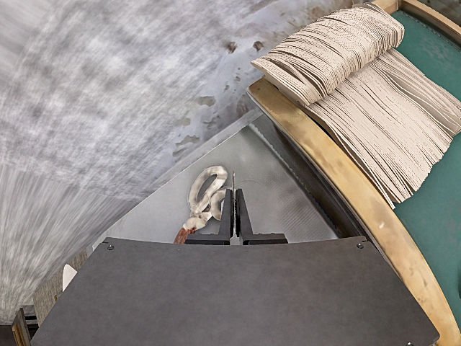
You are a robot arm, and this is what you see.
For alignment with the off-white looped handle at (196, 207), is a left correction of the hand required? Yep
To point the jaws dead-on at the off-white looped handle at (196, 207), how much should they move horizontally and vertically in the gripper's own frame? 57 millimeters left, then 59 millimeters down
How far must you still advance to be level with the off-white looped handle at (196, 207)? Approximately 91 millimeters
